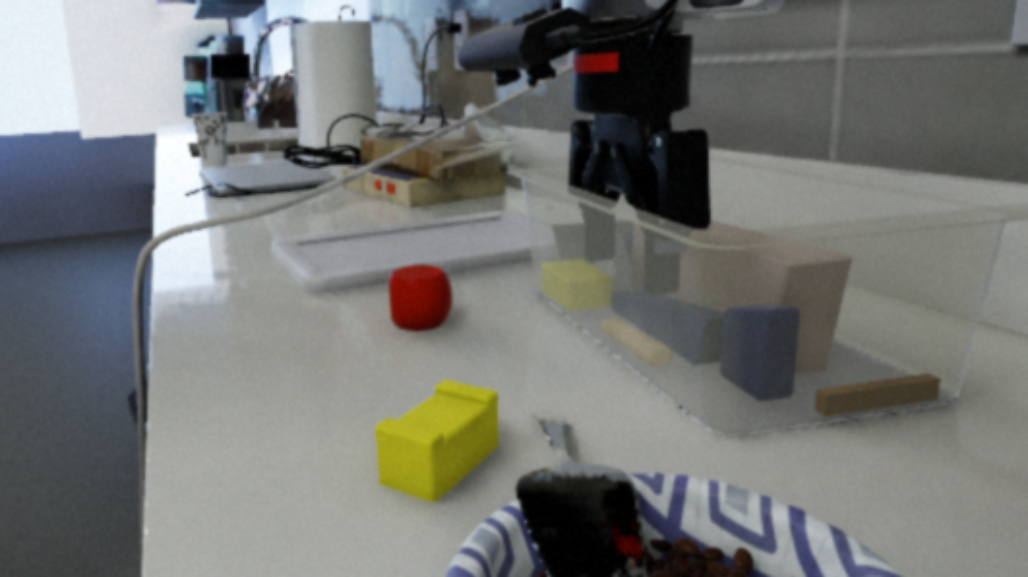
Not the length, the width: how wide is the yellow block near [452, 432]?
(A) 4.3 cm (B) 1.9 cm (C) 6.5 cm (D) 2.8 cm
Answer: A
Not the length, the width: how wide is the red rounded block near [411, 289]?
(A) 1.3 cm (B) 2.5 cm (C) 0.6 cm (D) 5.1 cm
Answer: D
Tell me the distance from the viewpoint to the spatula.
(A) 9.3 cm (B) 24.1 cm (C) 5.8 cm (D) 15.0 cm
Answer: B
Actual length of the yellow block near [452, 432], please.
(A) 7.4 cm (B) 4.1 cm
Answer: A
Can you measure the wooden box near [453, 190] to the spatula near [587, 558]?
(A) 92.1 cm (B) 38.3 cm (C) 59.4 cm
Answer: A
Which sits in front relative to the camera, the wooden box near [453, 190] or the bin lid near [481, 242]?
(A) the bin lid (B) the wooden box
Answer: A
